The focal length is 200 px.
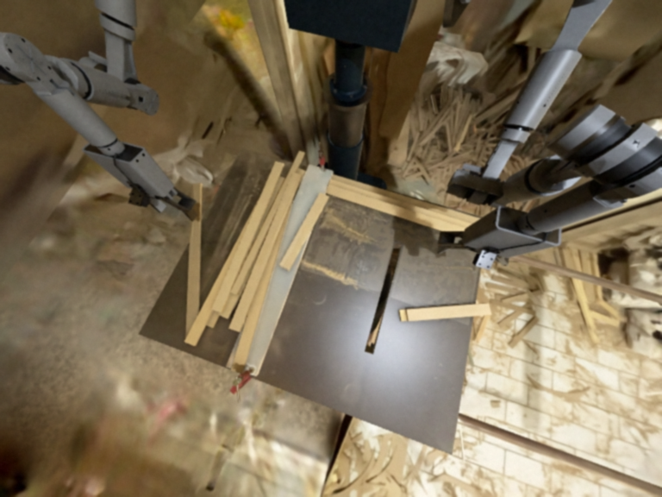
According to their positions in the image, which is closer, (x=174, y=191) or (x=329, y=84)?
(x=174, y=191)

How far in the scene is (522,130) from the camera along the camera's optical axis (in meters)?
0.397

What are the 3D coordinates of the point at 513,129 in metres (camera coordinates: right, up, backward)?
(0.368, 0.239, -0.402)

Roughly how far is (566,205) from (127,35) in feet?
2.749

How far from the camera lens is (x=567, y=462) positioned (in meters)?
0.538

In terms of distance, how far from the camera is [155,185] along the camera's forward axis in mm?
407

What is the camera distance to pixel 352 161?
87.6 centimetres

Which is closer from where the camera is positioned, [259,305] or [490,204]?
[490,204]

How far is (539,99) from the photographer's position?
0.369 meters

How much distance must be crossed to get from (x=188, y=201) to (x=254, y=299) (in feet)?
1.037

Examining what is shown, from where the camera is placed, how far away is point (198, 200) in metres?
0.718

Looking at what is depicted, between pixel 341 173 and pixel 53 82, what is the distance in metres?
0.803

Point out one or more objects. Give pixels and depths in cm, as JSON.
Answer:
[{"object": "long tan wood strip", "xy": [408, 214], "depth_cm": 67.8}]

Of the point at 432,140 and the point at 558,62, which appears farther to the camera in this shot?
the point at 432,140

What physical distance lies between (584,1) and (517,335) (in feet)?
5.385

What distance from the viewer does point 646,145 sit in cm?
18.1

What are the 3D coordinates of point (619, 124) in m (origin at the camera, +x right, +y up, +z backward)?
(0.270, 0.116, -0.187)

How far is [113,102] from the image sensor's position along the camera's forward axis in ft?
1.274
